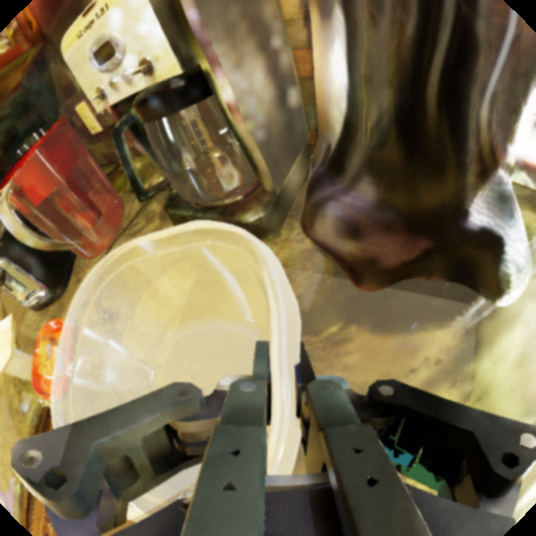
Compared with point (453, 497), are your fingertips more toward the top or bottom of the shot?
top

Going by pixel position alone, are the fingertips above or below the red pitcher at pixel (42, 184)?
below

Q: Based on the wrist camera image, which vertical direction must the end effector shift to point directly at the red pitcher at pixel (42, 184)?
up

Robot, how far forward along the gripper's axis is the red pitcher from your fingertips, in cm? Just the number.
15.5

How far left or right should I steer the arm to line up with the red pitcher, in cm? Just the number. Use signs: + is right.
-35.5

